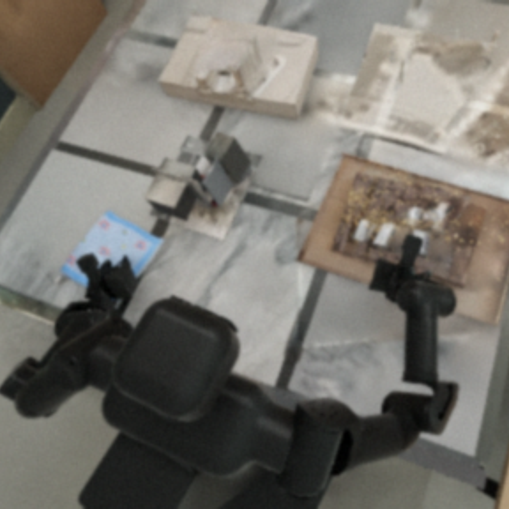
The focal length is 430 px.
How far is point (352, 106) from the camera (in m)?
1.605
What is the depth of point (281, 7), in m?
1.819
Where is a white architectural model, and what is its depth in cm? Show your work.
Pixel: (214, 78)
Endpoints: (171, 53), (310, 78)
Apparent size = √((310 - 171)² + (78 - 53)²) = 141 px
Physical size ≈ 56.1 cm
Depth = focal length × physical size / apparent size = 430 × 56.1 / 141 = 171.1 cm
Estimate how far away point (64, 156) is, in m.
1.662
